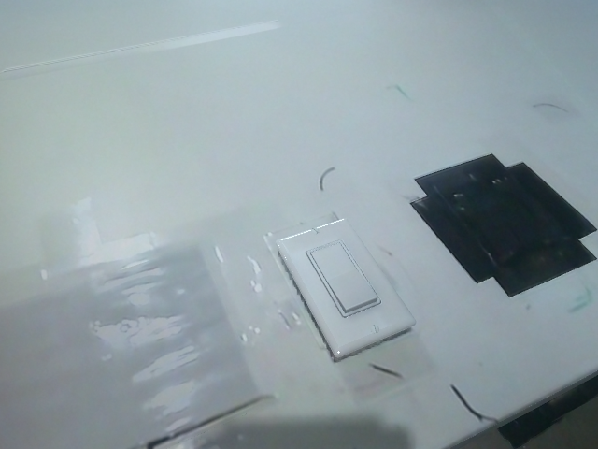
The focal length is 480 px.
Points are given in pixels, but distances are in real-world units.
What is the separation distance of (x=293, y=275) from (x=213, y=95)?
28.7 centimetres

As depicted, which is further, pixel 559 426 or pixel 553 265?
pixel 559 426

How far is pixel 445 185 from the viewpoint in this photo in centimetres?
48.1

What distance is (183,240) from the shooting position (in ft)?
1.39

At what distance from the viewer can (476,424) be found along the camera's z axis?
1.084 feet

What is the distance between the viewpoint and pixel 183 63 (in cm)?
60.6

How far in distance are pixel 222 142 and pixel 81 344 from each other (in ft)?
0.81

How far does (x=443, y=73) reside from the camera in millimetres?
615

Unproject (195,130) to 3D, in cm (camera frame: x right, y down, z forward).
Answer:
(-11.2, -10.2, 52.2)

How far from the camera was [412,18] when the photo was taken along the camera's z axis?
2.322 ft

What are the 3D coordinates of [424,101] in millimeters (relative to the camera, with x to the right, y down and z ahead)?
(150, -147, 573)

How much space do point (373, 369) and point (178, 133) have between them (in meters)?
0.32

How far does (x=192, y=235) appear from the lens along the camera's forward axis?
428mm

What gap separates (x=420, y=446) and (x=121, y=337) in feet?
0.75

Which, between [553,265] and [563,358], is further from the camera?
[553,265]

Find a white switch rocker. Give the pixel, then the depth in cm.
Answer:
(339, 266), 37.6 cm

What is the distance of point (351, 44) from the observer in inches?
25.68

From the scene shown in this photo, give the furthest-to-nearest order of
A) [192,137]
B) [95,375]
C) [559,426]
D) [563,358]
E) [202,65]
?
[559,426] → [202,65] → [192,137] → [563,358] → [95,375]
